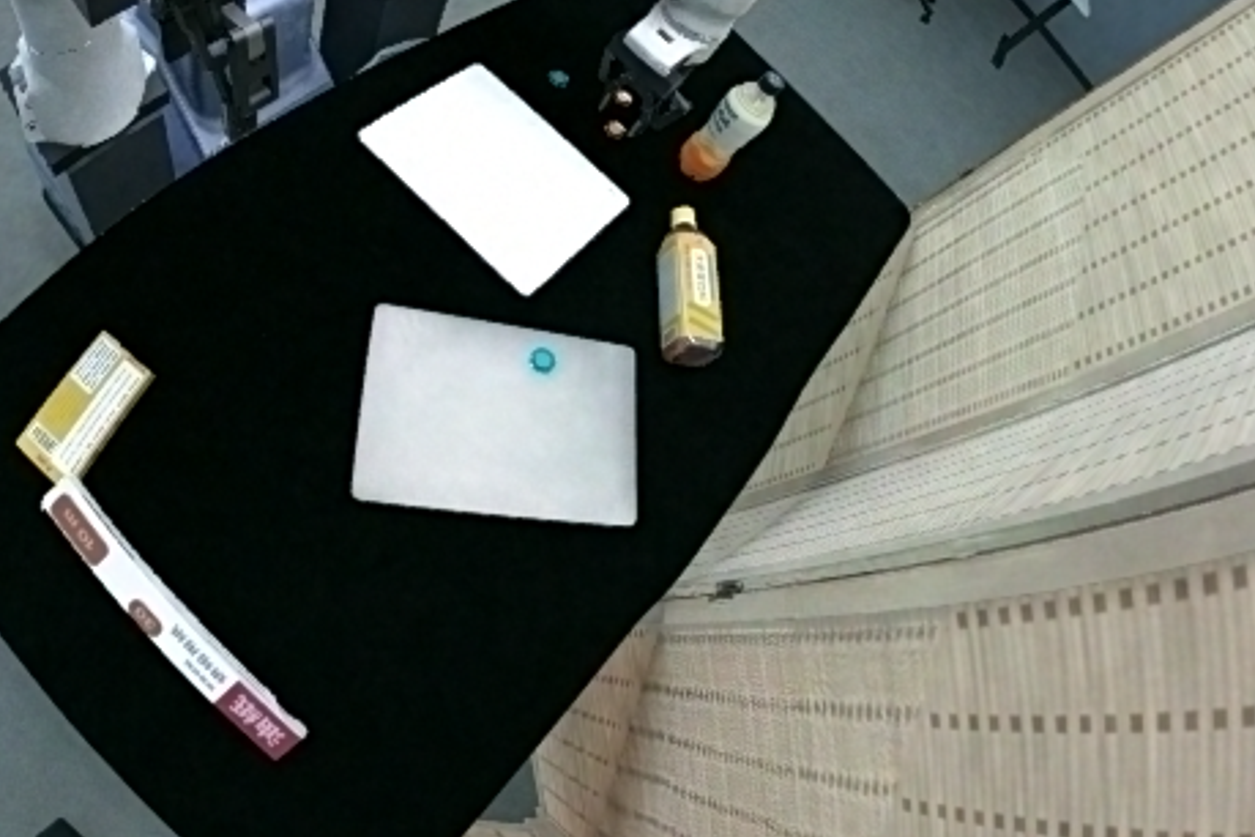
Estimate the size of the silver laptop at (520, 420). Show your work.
Physical size ≈ 29.8 cm
Edges: (361, 401), (634, 435)
Apparent size = √((634 - 361)² + (435 - 401)²) = 275 px
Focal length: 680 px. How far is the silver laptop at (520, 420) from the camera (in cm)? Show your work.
Depth = focal length × physical size / apparent size = 680 × 29.8 / 275 = 73.7 cm
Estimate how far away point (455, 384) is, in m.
0.70
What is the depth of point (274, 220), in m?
0.68
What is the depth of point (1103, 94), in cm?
79.3
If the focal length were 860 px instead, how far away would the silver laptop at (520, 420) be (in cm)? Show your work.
Depth = focal length × physical size / apparent size = 860 × 29.8 / 275 = 93.2 cm
